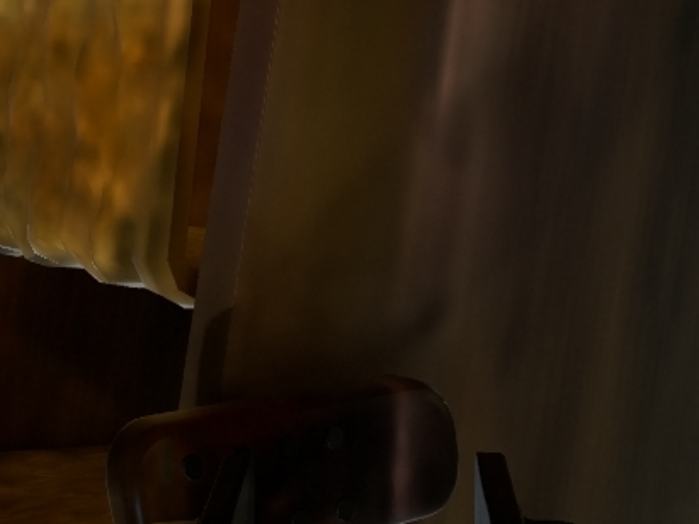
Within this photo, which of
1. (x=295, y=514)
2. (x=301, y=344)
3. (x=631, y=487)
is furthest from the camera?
(x=631, y=487)

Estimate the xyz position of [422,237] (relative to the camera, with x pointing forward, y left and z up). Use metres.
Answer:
(0.279, -0.021, 0.007)

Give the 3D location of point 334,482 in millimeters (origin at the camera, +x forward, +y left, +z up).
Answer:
(227, 4, -52)

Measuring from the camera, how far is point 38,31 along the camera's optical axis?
0.327 m

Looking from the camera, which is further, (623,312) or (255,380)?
(623,312)

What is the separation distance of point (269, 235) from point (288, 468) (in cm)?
5.6

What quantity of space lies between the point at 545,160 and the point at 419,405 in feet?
0.388

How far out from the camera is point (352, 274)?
10.22 inches

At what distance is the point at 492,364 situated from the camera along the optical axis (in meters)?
0.312

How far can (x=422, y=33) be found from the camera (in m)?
0.268

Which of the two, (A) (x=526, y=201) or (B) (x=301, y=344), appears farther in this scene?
(A) (x=526, y=201)

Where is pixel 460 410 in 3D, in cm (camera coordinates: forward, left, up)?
(30.2, -3.5, -4.7)

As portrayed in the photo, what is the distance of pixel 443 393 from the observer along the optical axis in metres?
0.295

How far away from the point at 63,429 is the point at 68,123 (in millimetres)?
329

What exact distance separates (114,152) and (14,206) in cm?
6.8

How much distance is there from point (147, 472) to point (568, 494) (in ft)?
0.664

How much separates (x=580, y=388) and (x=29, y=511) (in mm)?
271

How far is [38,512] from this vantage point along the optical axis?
462 millimetres

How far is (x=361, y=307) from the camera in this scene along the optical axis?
0.865ft

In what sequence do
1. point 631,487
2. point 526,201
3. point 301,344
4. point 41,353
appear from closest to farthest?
point 301,344 → point 526,201 → point 631,487 → point 41,353

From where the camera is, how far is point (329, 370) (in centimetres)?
25.8

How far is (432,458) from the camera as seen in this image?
0.792 feet

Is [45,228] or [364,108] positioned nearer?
[364,108]
